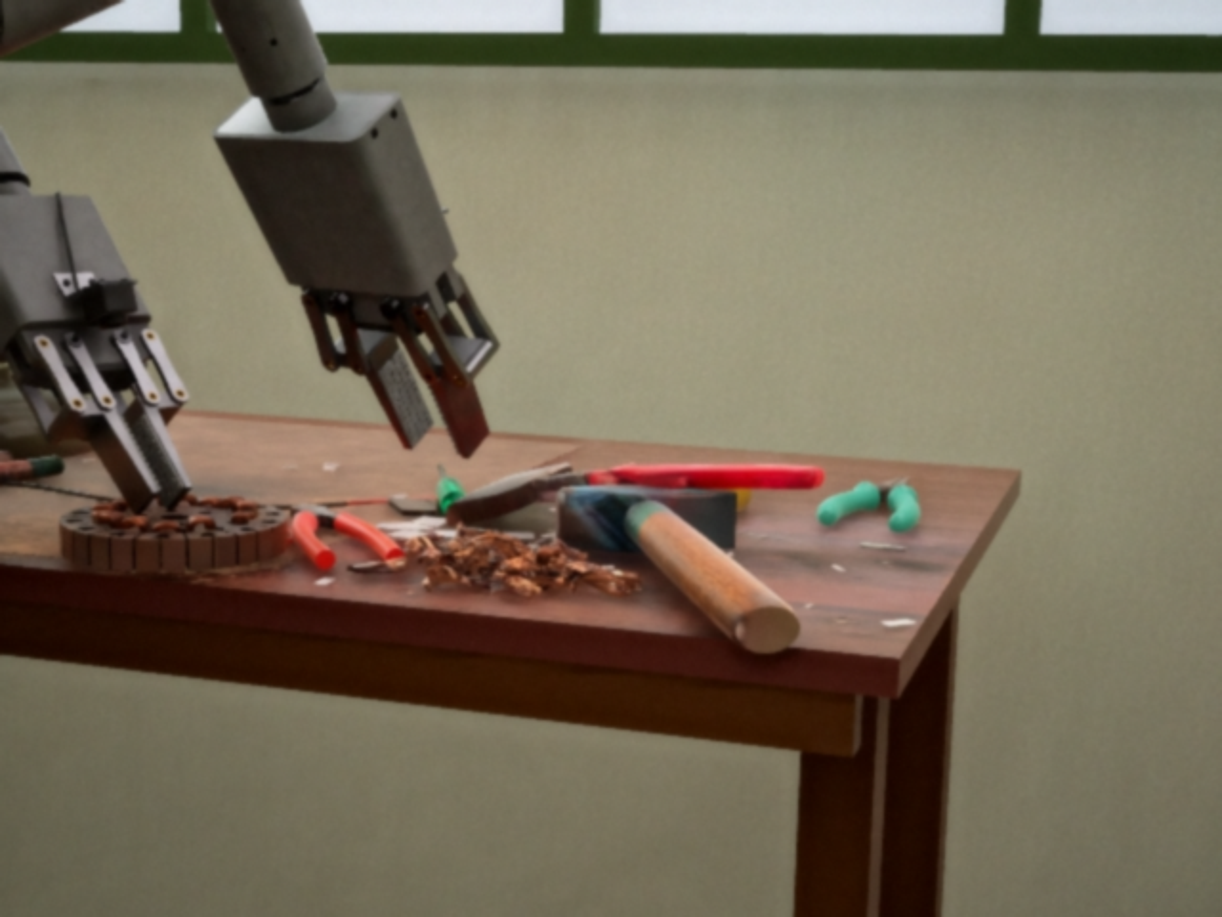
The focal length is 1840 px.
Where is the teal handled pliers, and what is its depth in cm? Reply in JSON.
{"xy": [904, 509], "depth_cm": 118.4}
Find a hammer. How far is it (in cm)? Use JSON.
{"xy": [686, 560], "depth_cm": 96.1}
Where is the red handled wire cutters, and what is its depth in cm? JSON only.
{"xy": [302, 512], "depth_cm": 112.4}
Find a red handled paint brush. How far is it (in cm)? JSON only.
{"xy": [522, 495], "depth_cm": 114.4}
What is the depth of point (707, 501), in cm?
109.7
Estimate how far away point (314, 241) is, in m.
0.929
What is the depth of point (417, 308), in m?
0.932
